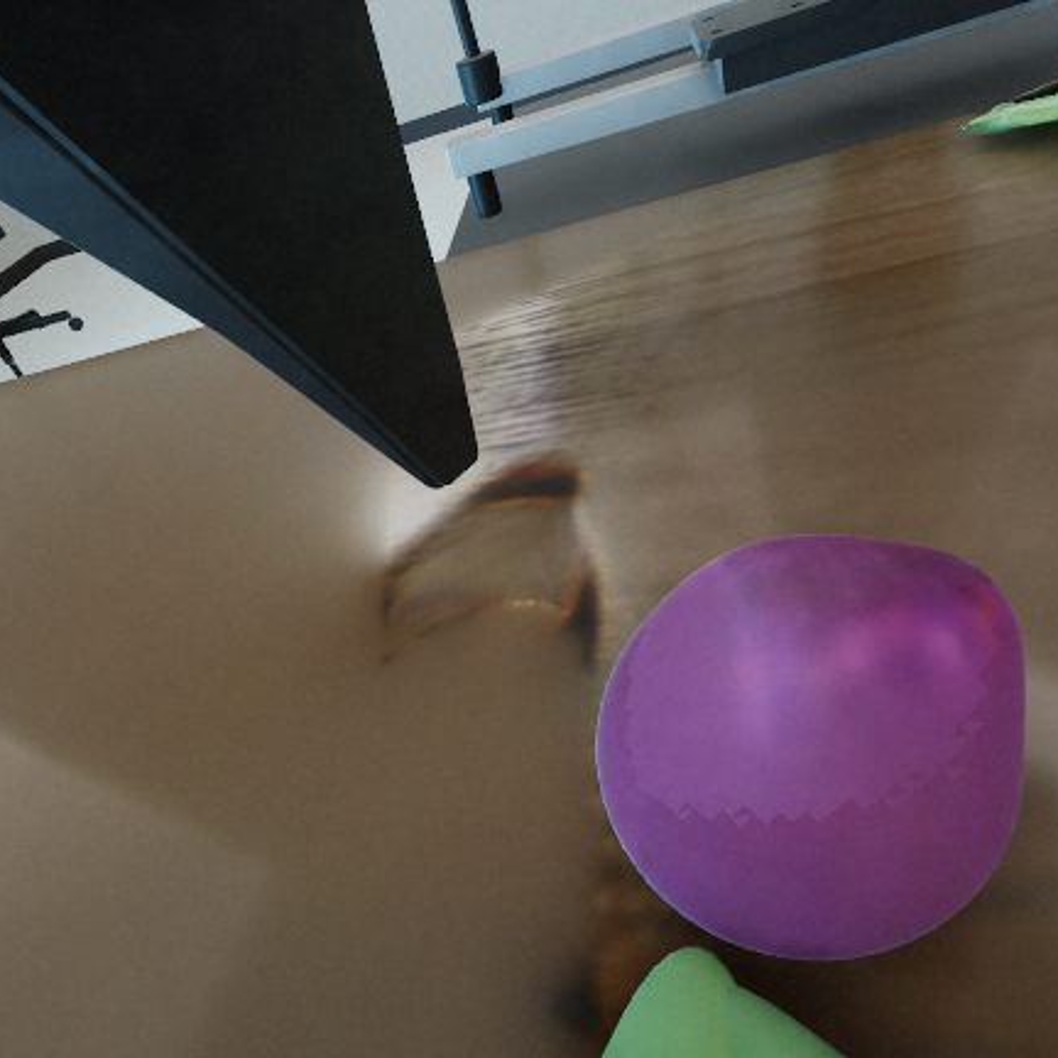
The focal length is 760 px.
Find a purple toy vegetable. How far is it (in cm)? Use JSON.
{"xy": [875, 789], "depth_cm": 7.6}
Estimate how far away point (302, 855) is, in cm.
13.6
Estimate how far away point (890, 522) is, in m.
0.15
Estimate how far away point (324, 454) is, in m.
0.24
